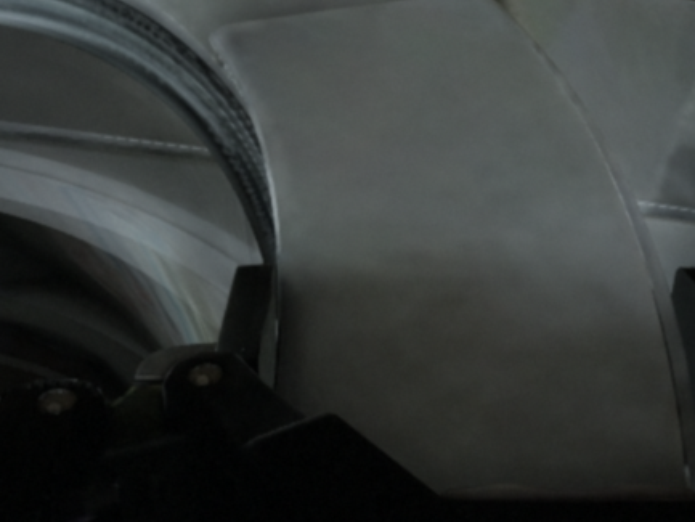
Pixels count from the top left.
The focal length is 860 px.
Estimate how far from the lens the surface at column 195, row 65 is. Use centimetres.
25.4 centimeters
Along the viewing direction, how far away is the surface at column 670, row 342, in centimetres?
14.7 centimeters
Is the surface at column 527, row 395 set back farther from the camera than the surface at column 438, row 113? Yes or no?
no
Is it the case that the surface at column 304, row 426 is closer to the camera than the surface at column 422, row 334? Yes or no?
yes
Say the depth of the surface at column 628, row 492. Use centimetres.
10.0 centimeters
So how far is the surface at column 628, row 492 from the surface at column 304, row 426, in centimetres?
3.9 centimeters
